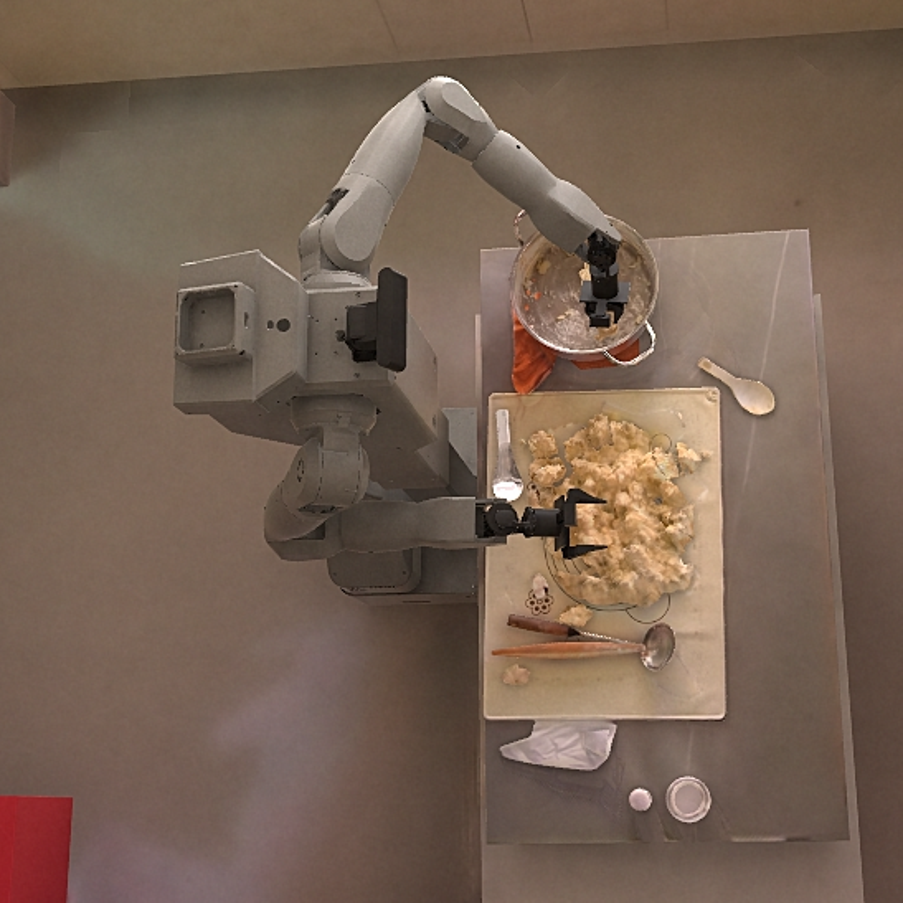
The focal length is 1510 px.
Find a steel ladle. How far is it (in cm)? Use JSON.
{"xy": [662, 654], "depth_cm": 310.3}
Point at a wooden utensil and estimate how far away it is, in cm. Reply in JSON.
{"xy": [598, 647], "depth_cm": 311.0}
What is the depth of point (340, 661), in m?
4.18
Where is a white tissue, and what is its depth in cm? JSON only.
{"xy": [568, 751], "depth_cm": 307.9}
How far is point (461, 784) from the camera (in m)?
4.05
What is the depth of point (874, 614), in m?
4.01
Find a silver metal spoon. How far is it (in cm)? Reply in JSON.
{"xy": [512, 482], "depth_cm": 324.9}
